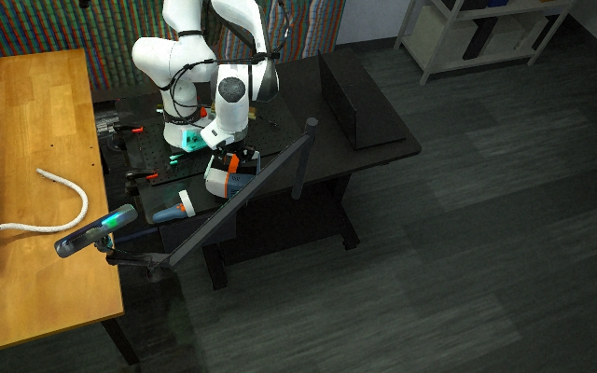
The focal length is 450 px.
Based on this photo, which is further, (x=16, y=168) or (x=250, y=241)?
(x=250, y=241)

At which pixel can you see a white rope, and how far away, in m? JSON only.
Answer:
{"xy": [79, 189], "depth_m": 1.493}

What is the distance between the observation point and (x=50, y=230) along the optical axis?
4.579 ft

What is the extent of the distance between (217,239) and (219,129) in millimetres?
596

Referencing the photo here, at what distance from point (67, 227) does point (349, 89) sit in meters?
1.222

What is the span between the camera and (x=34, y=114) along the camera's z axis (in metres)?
1.673

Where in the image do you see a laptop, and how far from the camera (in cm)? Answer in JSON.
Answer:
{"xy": [361, 123], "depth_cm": 184.4}

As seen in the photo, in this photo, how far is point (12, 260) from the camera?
1342 millimetres

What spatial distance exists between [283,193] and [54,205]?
43.28 inches

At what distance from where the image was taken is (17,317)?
125.1 cm

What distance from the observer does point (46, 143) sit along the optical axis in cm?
160.5

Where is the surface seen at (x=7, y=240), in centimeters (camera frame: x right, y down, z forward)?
(-88.8, 16.4, 137.7)

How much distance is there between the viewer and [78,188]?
149.5 cm

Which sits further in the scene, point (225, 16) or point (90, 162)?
point (90, 162)

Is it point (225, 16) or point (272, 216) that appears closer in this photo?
point (225, 16)

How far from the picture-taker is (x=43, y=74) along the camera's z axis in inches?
70.74

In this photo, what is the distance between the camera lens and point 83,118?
66.57 inches

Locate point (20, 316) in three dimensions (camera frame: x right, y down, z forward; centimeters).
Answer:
(-77.2, 36.2, 125.3)

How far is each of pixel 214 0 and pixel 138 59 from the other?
0.309m
